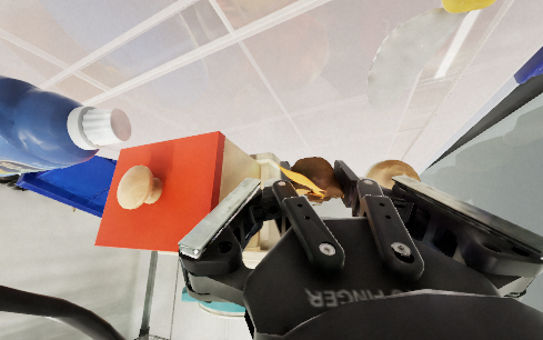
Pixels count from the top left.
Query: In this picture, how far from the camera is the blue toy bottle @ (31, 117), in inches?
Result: 3.8 in.
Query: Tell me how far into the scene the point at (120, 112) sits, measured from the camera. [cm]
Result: 11.8 cm.
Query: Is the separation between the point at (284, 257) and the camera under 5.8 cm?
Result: Nope.
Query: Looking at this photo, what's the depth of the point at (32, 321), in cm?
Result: 51.7 cm.
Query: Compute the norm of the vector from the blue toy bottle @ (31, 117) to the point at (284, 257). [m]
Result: 0.140 m.
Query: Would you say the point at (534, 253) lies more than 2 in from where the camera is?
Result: Yep.
